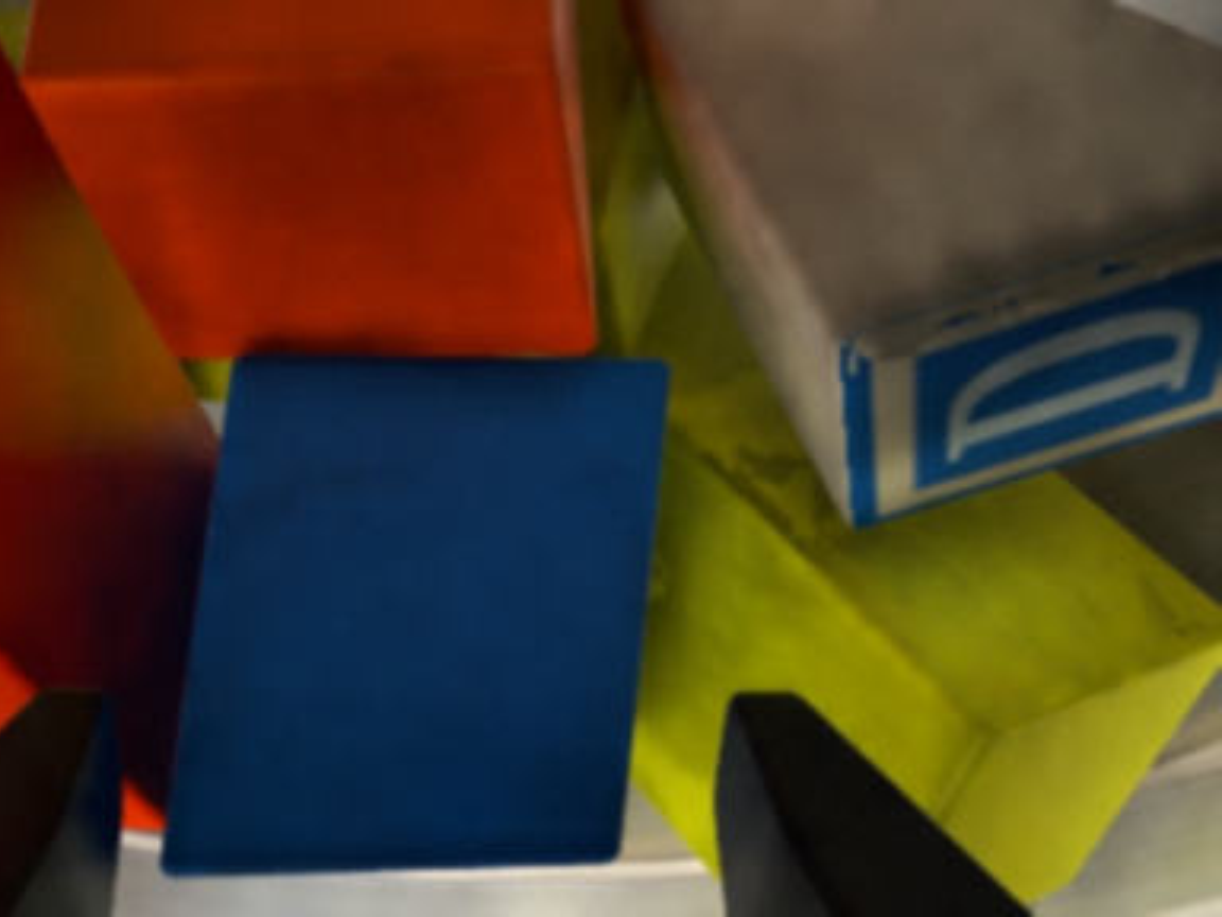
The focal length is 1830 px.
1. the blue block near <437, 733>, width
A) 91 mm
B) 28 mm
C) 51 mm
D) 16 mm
B
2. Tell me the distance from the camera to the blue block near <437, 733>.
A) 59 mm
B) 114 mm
B
